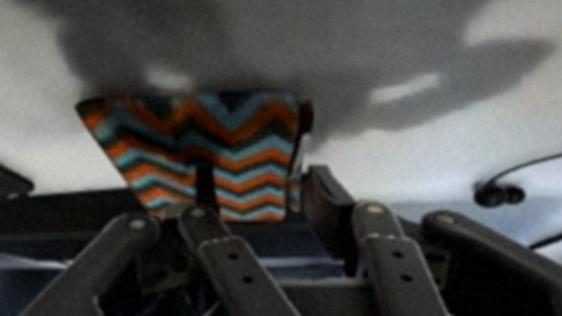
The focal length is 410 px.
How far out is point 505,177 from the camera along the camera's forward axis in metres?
0.238

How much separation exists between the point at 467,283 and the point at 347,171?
3.63 inches

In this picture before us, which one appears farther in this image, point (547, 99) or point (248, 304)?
point (547, 99)

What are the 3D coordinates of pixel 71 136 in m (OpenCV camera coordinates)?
(-0.094, -0.010, 0.168)

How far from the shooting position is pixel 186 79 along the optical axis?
13.6 cm

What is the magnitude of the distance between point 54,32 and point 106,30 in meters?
0.016

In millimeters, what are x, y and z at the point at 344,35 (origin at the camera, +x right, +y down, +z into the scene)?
(15, -34, 124)

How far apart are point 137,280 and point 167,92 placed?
66mm

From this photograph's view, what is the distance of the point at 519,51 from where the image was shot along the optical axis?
139 mm

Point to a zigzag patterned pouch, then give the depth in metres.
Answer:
[252,148], 0.151 metres

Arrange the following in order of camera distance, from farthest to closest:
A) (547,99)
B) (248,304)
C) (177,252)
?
(547,99) → (177,252) → (248,304)

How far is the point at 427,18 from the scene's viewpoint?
12.1 cm

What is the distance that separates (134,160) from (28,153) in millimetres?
68

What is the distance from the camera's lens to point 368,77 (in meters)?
0.144

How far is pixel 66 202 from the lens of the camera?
0.234 meters

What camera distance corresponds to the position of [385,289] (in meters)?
0.094

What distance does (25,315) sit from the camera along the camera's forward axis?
0.248 ft
